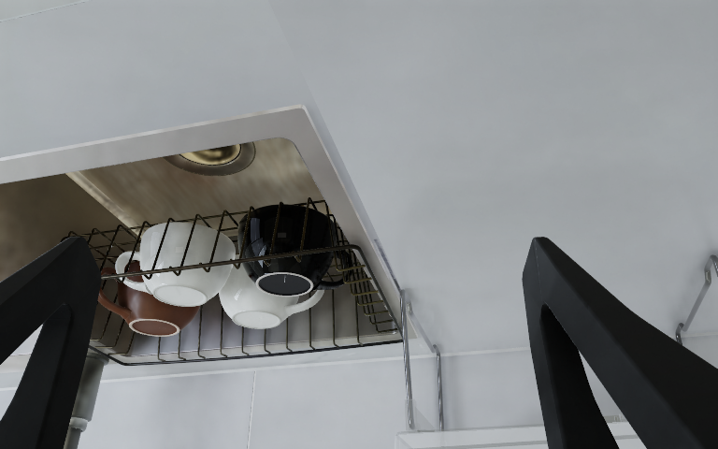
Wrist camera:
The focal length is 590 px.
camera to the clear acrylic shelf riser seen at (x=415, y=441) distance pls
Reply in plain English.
Close to 50.8cm.

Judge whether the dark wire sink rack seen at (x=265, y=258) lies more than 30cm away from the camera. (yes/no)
Yes.

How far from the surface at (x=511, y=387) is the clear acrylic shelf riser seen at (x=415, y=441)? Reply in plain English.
They're about 26.4cm apart.

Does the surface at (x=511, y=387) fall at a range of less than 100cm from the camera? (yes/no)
Yes.

